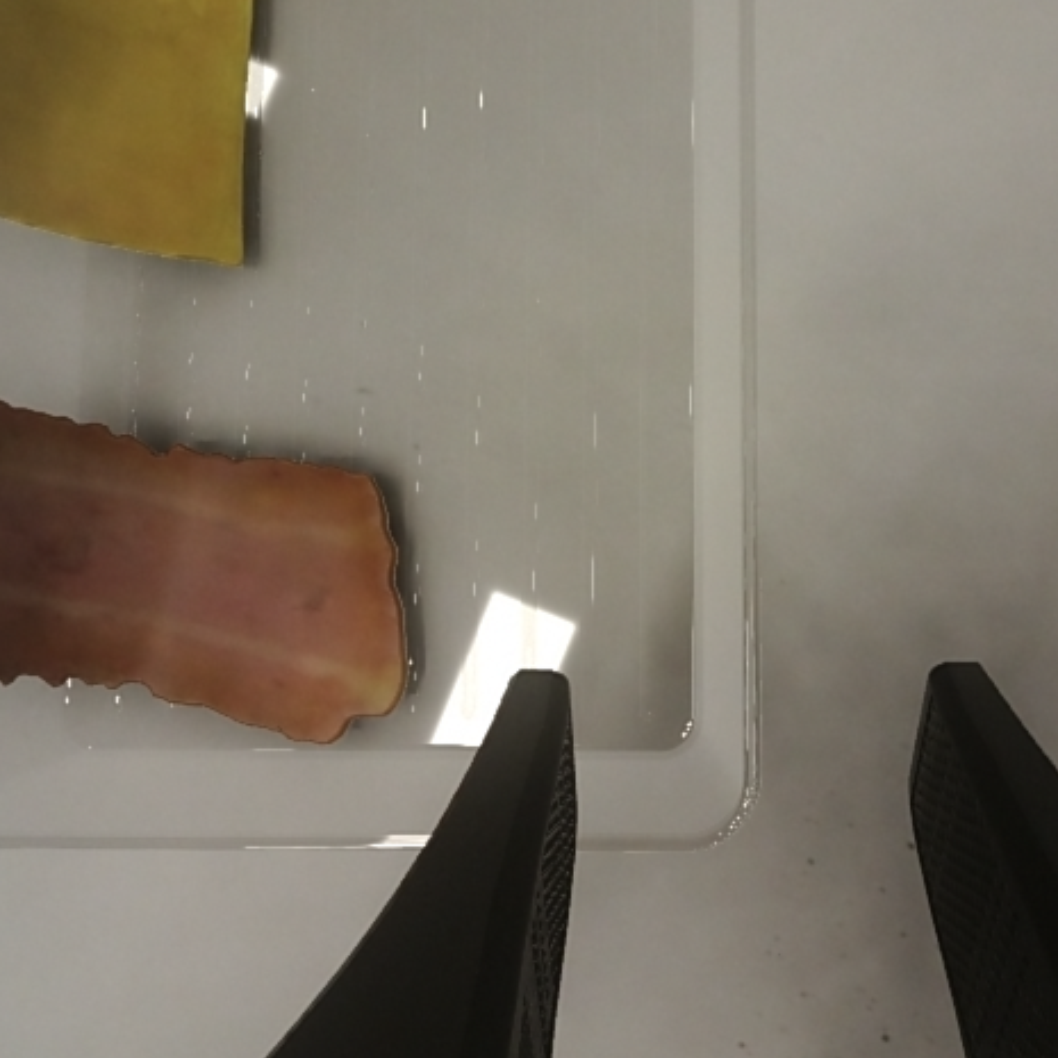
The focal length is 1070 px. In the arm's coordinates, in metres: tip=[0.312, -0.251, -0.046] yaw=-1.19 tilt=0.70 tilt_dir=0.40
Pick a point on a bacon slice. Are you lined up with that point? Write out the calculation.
Bacon slice: at (237, 581)
Going straight down, the gripper lands at: (736, 703)
Error right in the image ≈ -0.089 m
Error up in the image ≈ 0.017 m
Image right, in the arm's axes = (cos(yaw), sin(yaw)) = (cos(-1.19), sin(-1.19)) = (0.372, -0.928)
Image up, in the arm's axes = (-sin(yaw), cos(yaw)) = (0.928, 0.372)
Move = error right · image right + error up · image up = -0.089 · (0.372, -0.928) + 0.017 · (0.928, 0.372) = (-0.017, 0.089) m
Goal = tip + move = (0.312, -0.251) + (-0.017, 0.089) = (0.295, -0.162) m
Length of the move = √((-0.017)² + 0.089²) = 0.091 m
Lined up (within 0.02 m)? 0.091 ≥ 0.02, so no
